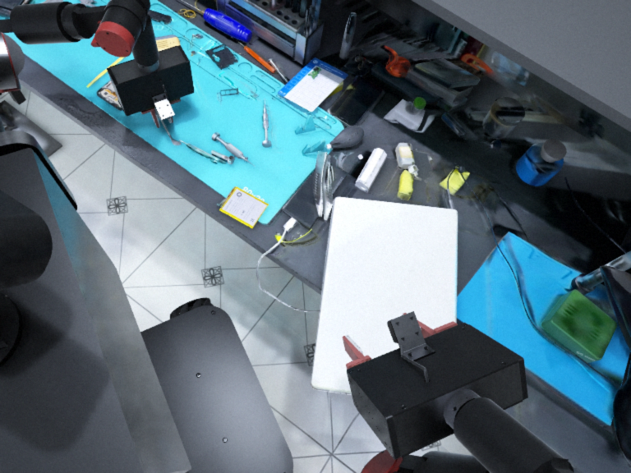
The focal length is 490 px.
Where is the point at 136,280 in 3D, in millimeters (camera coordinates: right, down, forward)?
(-645, 159, 1777)

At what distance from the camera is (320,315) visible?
2.967 ft

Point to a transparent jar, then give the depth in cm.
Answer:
(504, 107), 110.2 cm

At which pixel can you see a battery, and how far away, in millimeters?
(241, 209), 989 millimeters

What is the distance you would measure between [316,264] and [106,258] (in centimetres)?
43.2

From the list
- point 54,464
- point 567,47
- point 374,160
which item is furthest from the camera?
point 374,160

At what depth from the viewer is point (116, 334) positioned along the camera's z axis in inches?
18.24

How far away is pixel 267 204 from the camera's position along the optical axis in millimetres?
1000

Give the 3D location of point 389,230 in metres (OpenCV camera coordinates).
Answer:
(0.148, -0.012, 0.978)

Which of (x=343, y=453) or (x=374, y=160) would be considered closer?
(x=374, y=160)

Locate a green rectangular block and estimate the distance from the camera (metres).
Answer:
(568, 319), 0.913 metres

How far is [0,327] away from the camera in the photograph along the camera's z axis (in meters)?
0.36

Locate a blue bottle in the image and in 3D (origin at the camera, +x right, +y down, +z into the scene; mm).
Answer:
(543, 161), at (488, -161, 1054)

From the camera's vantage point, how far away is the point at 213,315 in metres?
1.45

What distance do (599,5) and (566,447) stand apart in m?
0.74

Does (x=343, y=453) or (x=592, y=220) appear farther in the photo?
(x=343, y=453)

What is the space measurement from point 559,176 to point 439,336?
794 mm

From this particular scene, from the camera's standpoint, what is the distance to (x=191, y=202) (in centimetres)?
101.1

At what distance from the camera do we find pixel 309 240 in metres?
0.99

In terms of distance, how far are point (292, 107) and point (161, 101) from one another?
0.969ft

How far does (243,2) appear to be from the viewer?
3.686 feet
